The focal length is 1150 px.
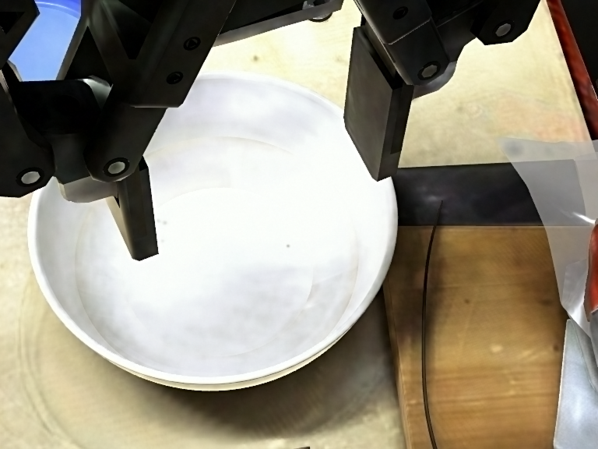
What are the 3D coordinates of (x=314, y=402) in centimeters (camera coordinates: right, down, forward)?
(0.6, 7.2, 46.3)

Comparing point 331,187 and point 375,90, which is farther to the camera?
point 331,187

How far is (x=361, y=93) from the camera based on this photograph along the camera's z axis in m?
0.287

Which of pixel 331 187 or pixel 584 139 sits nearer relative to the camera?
pixel 331 187

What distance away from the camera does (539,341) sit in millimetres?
457

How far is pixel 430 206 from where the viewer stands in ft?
1.599

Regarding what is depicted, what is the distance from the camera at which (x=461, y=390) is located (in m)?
0.446

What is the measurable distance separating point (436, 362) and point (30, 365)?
0.164 metres

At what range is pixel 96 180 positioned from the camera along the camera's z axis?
25.1cm

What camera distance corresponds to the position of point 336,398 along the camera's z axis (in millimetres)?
464

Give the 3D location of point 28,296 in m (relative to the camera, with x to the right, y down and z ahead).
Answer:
(-0.114, 0.030, 0.485)

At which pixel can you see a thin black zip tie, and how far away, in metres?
(423, 316), 0.457 metres

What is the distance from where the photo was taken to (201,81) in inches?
19.12

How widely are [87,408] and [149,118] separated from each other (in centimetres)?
25.1

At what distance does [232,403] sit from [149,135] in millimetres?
242

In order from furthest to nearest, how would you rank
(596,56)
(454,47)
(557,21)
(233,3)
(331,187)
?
(596,56), (557,21), (331,187), (454,47), (233,3)

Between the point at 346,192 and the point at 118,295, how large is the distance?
0.105m

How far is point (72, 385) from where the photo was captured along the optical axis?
1.525 feet
